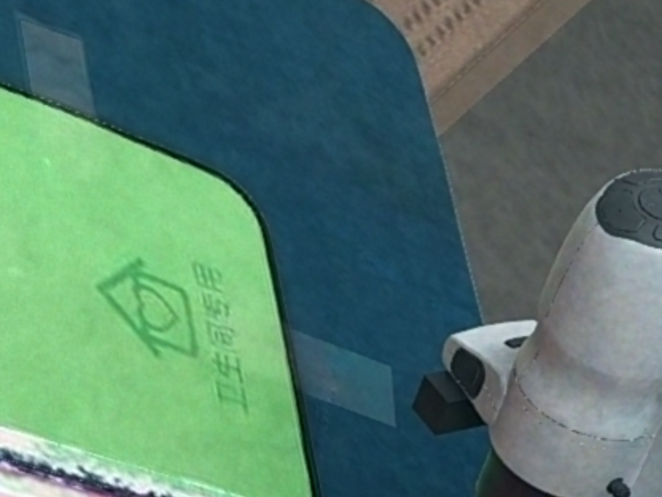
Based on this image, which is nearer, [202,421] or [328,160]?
[202,421]

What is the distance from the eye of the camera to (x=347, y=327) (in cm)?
214.2

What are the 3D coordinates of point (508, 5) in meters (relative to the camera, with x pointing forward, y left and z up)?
(2.893, -0.159, 0.217)

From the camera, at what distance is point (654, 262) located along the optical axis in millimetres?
1691

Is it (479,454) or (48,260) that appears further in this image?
(479,454)

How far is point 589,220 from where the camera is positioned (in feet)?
5.628

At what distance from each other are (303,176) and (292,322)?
0.472ft

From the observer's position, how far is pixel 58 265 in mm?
1978

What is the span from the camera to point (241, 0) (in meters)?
2.286

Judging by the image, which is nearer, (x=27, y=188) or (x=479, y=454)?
(x=27, y=188)

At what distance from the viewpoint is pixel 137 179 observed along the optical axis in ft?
6.827

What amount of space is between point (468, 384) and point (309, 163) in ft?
1.425

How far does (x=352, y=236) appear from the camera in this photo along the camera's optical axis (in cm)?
220.7

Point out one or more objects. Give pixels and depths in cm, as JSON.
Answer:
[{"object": "green mat", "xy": [163, 336], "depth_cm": 200.4}]

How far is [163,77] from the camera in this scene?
85.44 inches

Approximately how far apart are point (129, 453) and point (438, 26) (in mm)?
1060

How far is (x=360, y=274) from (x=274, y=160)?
0.321 feet

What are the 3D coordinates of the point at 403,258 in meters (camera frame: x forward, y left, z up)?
(2.231, -0.050, -0.007)
